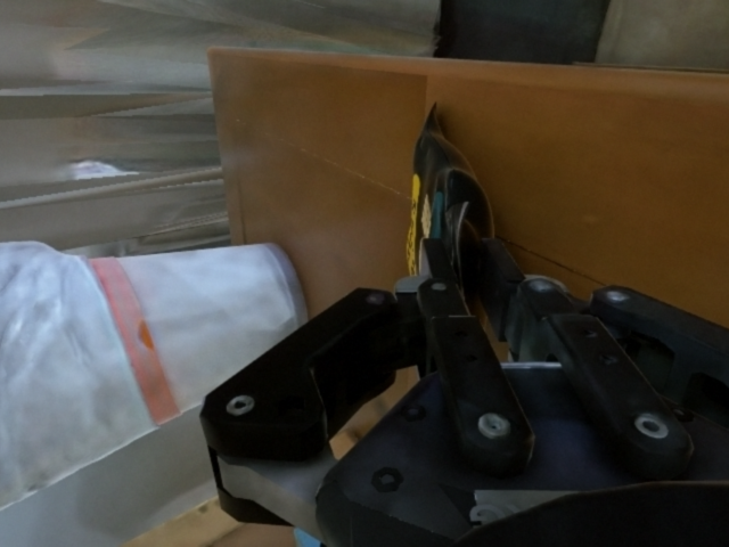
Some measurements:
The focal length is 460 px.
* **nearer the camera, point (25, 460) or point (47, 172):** point (25, 460)
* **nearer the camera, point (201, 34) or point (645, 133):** point (645, 133)
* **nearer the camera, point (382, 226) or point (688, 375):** point (688, 375)
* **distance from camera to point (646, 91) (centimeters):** 17.5
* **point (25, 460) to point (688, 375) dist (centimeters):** 50.3
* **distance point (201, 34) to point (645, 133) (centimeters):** 121.1
